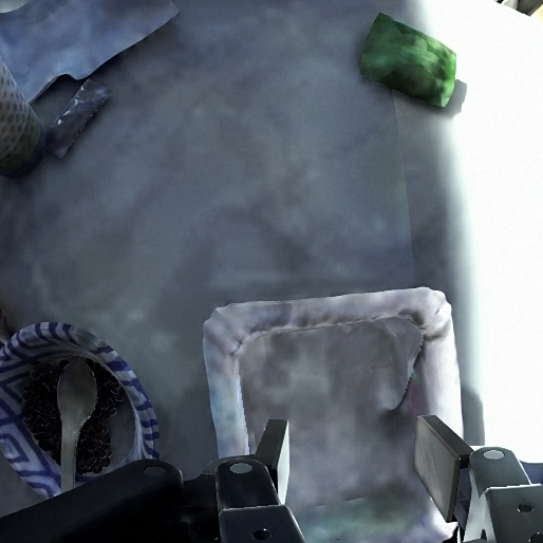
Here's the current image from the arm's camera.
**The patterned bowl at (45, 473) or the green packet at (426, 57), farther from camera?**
That would be the green packet.

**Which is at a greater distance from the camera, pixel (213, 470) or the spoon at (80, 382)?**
The spoon at (80, 382) lies farther out.

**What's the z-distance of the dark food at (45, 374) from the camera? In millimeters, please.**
244 millimeters or so.

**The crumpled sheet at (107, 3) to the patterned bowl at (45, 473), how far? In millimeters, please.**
approx 448 millimeters

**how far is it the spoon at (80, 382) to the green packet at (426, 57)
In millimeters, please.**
The distance is about 425 millimeters.

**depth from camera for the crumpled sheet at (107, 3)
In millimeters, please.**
Depth: 280 millimeters.

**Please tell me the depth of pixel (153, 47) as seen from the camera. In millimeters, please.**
287 millimeters or so.

